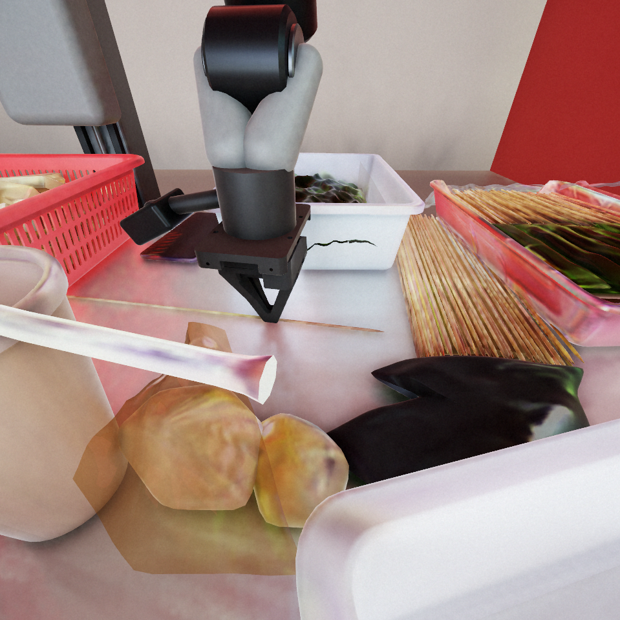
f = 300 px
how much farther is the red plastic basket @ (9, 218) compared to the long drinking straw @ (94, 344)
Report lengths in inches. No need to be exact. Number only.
6
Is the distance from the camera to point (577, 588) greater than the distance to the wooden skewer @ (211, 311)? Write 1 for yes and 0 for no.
0
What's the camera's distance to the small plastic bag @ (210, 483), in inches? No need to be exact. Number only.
5
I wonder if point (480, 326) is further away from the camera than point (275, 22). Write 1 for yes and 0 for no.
1
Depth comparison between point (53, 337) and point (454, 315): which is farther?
point (454, 315)
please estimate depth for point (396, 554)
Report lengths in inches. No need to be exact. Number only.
3
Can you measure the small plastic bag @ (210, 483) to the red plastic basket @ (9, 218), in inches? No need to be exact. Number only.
11
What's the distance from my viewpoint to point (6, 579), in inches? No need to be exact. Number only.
6
